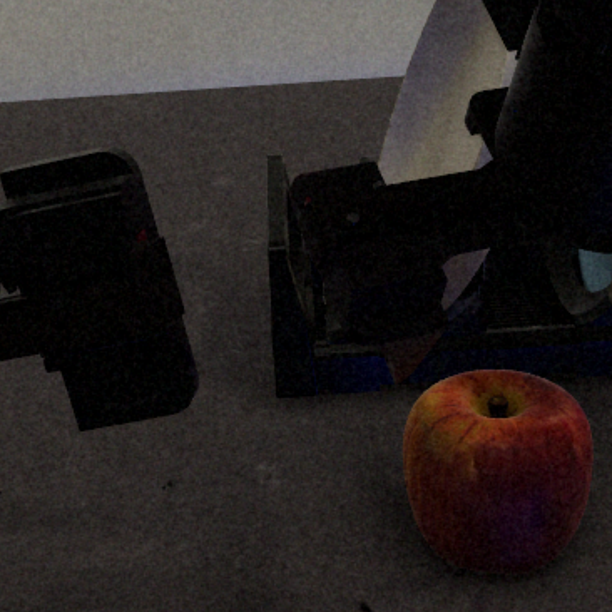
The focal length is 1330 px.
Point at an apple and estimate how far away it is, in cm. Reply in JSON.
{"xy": [484, 485], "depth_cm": 46.9}
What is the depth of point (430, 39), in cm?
69.8
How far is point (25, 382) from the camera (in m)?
0.638
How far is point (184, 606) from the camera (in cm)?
49.2
